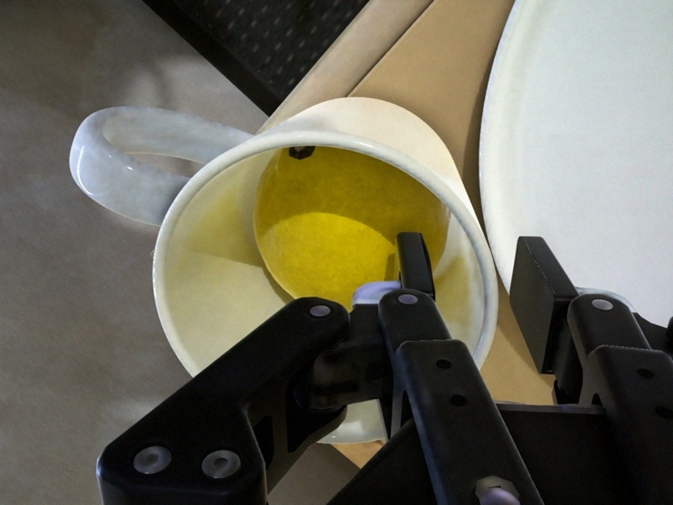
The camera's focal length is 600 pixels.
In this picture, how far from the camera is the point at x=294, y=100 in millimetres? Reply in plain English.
Along the camera's viewing axis, the point at x=294, y=100 is 274 mm out.
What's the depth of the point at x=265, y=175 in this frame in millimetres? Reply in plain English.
The camera is separated from the point at x=265, y=175 by 197 mm.
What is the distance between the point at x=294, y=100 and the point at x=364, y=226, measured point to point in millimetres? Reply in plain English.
A straight line from the point at x=294, y=100 to the point at x=364, y=226 would be 116 mm long.
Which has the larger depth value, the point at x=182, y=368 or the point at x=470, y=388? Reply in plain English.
Measured from the camera, the farther of the point at x=182, y=368 and the point at x=470, y=388 is the point at x=182, y=368.
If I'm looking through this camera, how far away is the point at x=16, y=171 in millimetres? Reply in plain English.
The distance from the camera to the point at x=16, y=171 is 427 mm.
